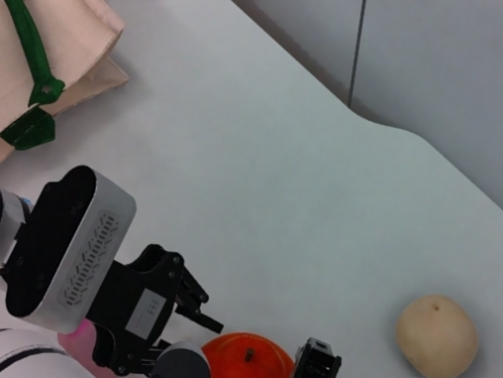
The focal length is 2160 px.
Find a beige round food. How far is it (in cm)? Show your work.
Position in the image: (447, 348)
Opposite edges: (411, 303), (464, 369)
Apparent span = √((464 − 411)² + (369 − 303)²) = 85 px
Actual span ≈ 6.0 cm
Depth = focal length × actual span / apparent span = 2160 × 6.0 / 85 = 152.5 cm
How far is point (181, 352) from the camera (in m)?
1.247
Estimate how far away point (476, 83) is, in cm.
151.5
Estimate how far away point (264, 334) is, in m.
1.561
